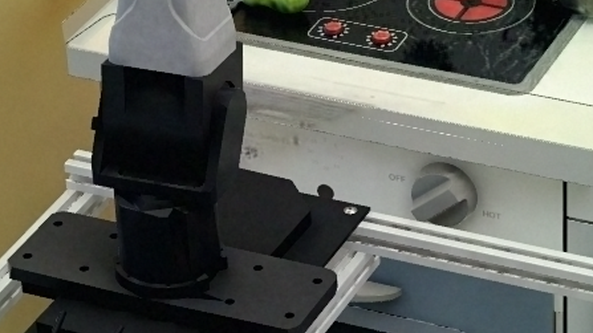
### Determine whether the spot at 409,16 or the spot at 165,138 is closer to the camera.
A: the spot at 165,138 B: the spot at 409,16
A: the spot at 165,138

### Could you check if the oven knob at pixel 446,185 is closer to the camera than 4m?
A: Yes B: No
A: Yes

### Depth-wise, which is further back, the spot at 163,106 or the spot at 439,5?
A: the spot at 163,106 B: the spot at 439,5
B: the spot at 439,5

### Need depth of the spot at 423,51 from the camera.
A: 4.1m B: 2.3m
B: 2.3m

